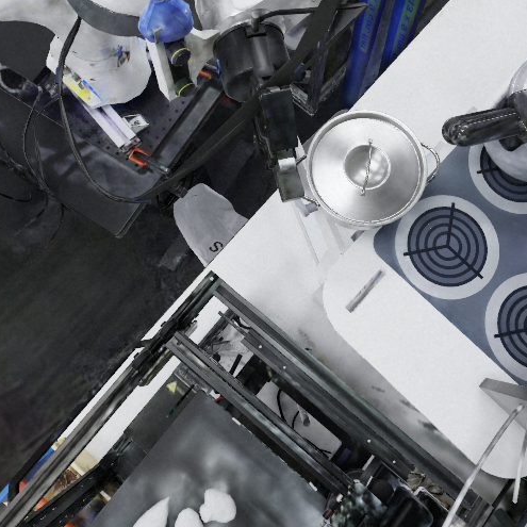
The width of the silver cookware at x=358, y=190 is 12.0 cm.
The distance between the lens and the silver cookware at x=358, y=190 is 46.1 cm.
